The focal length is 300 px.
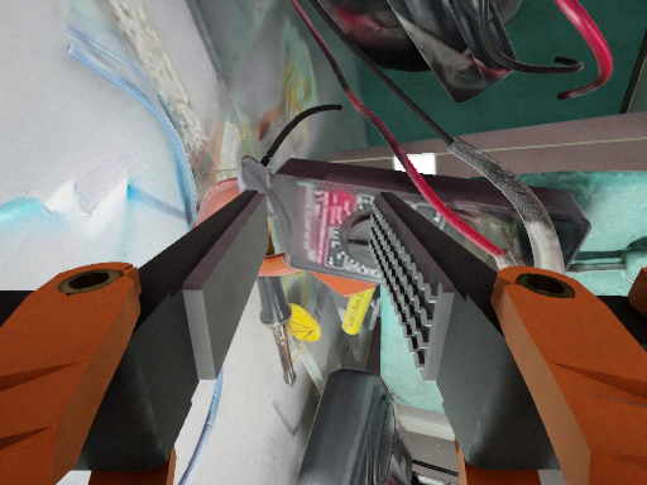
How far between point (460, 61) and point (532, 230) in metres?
0.114

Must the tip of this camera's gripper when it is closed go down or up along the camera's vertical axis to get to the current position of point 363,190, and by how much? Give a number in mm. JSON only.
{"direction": "up", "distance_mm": 19}

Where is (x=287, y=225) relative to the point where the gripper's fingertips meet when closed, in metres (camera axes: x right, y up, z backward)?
(-0.019, 0.002, -0.069)

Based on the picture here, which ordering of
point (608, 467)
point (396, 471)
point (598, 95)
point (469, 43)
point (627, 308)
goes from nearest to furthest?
point (608, 467) → point (627, 308) → point (469, 43) → point (396, 471) → point (598, 95)

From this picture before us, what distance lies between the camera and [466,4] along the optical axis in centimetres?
14.9

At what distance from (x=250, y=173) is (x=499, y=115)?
57.5cm

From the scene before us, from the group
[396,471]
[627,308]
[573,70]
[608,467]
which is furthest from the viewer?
[396,471]

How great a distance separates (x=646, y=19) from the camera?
17.04 inches

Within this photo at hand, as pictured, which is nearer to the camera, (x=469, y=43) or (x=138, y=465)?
(x=138, y=465)

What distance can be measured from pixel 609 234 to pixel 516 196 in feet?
0.272

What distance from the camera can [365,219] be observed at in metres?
0.156

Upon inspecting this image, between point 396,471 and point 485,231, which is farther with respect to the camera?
point 396,471

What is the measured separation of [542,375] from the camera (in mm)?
26

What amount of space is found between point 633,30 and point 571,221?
1.816 feet

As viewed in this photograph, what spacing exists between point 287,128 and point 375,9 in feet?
0.355

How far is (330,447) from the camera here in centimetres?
28.2

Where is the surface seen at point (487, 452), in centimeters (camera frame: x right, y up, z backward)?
(2.2, -2.9, -4.1)

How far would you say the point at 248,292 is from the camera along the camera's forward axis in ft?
0.259

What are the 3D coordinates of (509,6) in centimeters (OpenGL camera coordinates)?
(12.3, 15.6, -20.1)

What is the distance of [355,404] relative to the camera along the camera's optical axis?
1.000 feet

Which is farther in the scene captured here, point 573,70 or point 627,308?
point 573,70

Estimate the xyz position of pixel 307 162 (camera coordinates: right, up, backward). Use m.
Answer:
(-0.009, 0.047, -0.178)

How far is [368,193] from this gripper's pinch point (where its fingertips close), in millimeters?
53

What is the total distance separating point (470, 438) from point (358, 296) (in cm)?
19.6

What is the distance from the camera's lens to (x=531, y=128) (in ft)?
0.964

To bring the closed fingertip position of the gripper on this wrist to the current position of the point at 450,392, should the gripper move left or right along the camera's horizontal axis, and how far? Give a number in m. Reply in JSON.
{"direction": "right", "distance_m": 0.022}

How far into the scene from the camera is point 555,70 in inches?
5.47
